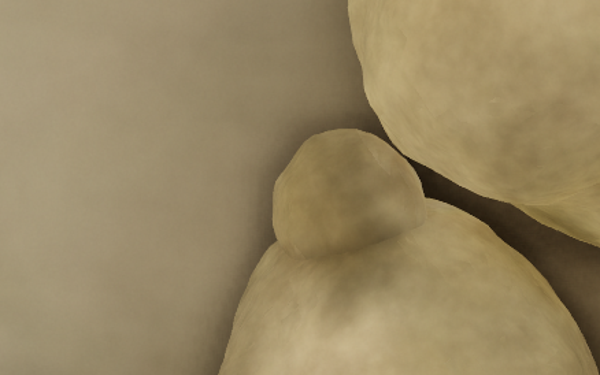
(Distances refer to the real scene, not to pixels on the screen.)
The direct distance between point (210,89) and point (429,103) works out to 5.9cm.
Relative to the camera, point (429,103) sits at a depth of 15.8cm.
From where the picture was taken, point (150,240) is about 20.7cm away.
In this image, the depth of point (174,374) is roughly 20.4cm.
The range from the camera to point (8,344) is 20.4cm.
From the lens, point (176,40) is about 21.1cm away.
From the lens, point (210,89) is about 21.0cm away.
